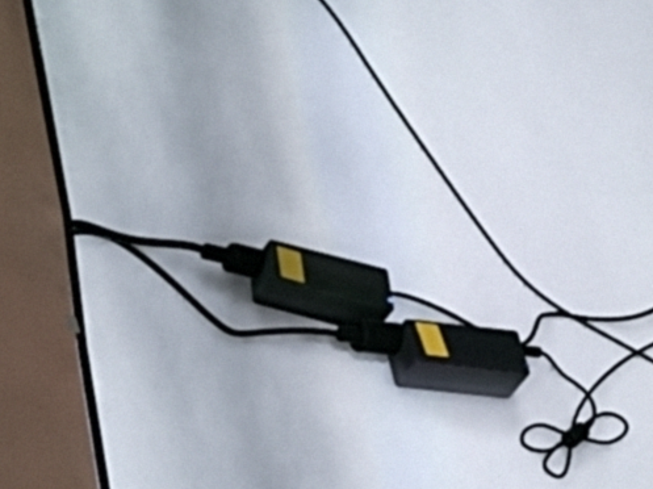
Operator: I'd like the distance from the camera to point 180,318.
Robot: 3.4 m
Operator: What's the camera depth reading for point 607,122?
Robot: 3.8 m
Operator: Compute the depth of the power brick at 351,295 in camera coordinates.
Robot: 3.4 m
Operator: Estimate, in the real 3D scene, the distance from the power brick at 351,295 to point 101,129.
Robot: 0.2 m
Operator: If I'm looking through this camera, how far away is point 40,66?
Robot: 3.5 m
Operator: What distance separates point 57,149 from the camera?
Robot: 3.4 m
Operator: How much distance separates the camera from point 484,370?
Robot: 3.5 m
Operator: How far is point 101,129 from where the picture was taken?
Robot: 3.5 m
